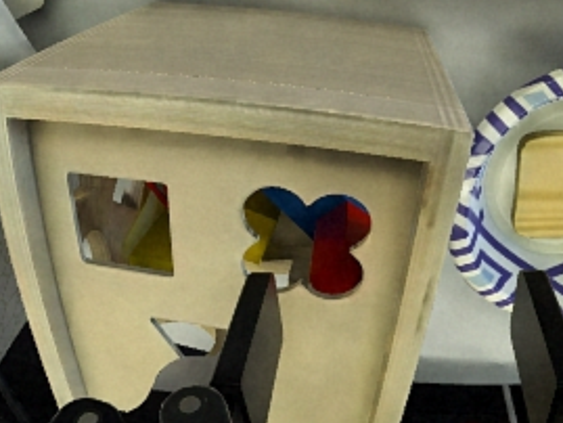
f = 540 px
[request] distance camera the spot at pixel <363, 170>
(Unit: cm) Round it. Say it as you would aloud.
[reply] Fifteen centimetres
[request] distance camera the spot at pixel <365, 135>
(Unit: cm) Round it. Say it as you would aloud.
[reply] Thirteen centimetres
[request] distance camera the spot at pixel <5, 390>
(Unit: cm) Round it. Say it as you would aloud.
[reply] One hundred fifty-three centimetres
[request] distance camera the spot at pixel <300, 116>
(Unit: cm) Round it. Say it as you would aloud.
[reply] Thirteen centimetres
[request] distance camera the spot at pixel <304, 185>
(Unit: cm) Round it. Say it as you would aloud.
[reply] Fifteen centimetres
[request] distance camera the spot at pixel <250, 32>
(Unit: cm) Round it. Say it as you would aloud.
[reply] Twenty centimetres
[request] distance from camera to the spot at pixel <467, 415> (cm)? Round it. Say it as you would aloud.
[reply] One hundred thirty-four centimetres
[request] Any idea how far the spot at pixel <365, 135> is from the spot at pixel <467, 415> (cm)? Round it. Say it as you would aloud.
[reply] One hundred forty-three centimetres
